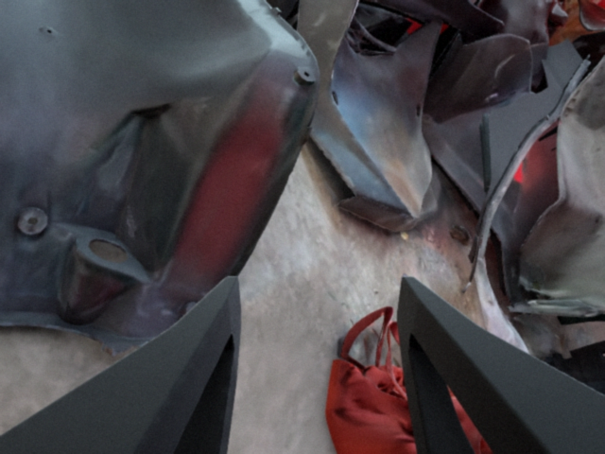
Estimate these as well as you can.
closer one (point (445,407), point (486,271)) = Point (445,407)
depth to point (331,432) = 51.4 cm
nearest pick (point (570,258), point (252,66)) = Point (252,66)
farther object (point (524,211) | point (69,159)) = Point (524,211)
point (570,258) ↔ point (445,407) distance = 85.7 cm
distance from point (486,271) to point (252,66) = 63.4 cm
